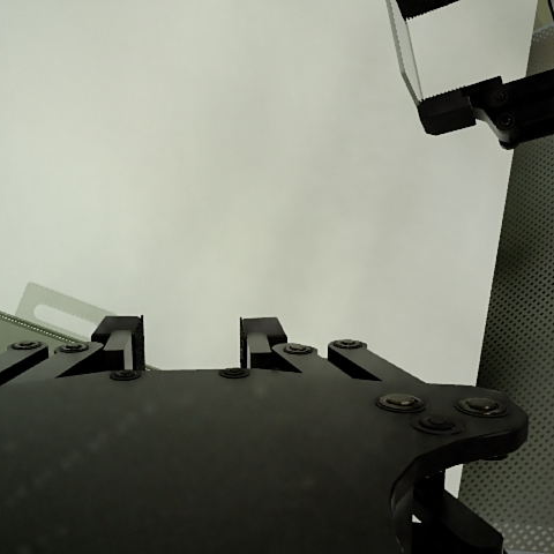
I need to line up with the short clear divider. How far sideways? [inches] Tell me briefly.
3.0 inches right or so.
Q: fingertip offset to the spot at (x=34, y=174) in gripper frame? [inches] Tell me briefly.
3.1 inches left, 1.3 inches up and 6.8 inches forward in the gripper frame.
How far do you have to raise or lower the gripper, in its own frame, to point straight at the short clear divider? [inches] Tell me briefly.
You need 2.9 inches up.
